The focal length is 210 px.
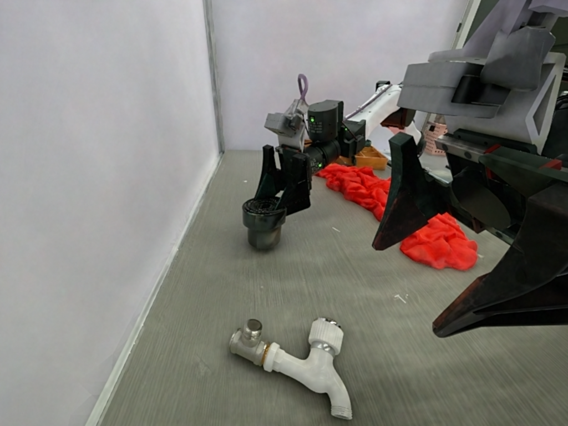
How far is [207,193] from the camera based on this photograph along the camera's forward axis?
1.987 ft

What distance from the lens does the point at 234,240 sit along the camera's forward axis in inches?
17.04

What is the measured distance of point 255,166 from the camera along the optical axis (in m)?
0.824

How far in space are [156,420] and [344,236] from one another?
39.5 centimetres

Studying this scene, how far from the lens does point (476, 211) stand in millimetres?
166

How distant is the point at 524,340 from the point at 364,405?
0.253m

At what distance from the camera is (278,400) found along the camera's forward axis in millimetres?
216

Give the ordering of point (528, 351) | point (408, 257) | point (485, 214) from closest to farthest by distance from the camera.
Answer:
point (485, 214)
point (528, 351)
point (408, 257)

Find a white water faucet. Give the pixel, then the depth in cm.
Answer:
(324,342), 23.6 cm

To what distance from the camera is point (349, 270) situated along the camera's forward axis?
1.233 feet

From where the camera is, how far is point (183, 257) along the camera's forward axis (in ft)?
1.259

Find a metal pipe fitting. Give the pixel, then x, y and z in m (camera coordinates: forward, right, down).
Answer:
(243, 344), at (0.236, -0.046, 0.149)

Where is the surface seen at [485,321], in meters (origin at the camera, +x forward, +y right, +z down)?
(0.147, 0.142, 0.076)

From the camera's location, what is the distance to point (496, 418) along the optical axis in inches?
8.38

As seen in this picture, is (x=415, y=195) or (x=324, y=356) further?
(x=324, y=356)

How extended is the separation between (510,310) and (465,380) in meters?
0.186

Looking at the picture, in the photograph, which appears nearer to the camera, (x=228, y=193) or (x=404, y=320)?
(x=404, y=320)

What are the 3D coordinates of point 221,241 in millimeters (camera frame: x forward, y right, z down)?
(428, -128, 58)

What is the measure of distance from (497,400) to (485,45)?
1.109 ft
